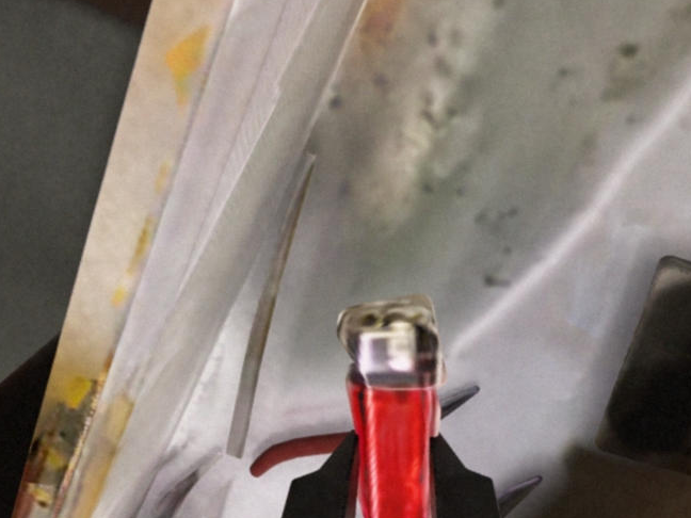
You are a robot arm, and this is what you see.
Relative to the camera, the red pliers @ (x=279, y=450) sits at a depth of 312 millimetres.
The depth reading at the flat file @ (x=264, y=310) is 288 millimetres.
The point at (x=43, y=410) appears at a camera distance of 235 millimetres.
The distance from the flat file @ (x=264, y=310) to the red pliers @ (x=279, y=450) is 73 millimetres.
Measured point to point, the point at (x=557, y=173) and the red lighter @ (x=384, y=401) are 112 millimetres apart.
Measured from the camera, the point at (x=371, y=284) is 269 millimetres away.
